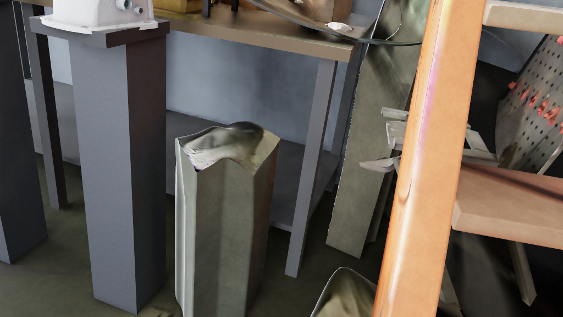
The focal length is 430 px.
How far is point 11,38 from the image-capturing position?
42.49 inches

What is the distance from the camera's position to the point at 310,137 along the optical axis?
3.775 ft

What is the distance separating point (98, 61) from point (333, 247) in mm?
1006

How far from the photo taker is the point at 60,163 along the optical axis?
4.837 feet

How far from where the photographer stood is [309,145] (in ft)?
3.813

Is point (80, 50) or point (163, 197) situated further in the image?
point (163, 197)

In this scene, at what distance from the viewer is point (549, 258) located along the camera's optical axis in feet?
3.114

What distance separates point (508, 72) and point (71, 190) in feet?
5.566

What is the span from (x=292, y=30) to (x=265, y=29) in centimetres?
8.2

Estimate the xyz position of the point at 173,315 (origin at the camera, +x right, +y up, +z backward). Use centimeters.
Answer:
(-29.7, -43.2, -117.0)

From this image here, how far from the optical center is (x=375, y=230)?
5.123 feet

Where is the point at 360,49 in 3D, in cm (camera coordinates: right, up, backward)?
(29.8, 40.7, -159.5)

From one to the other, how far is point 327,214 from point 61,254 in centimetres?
95.3

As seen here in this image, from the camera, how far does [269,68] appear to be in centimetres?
181.5

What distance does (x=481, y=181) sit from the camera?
69.4 cm

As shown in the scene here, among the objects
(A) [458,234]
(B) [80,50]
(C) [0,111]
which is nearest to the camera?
(B) [80,50]

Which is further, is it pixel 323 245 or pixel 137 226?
pixel 323 245
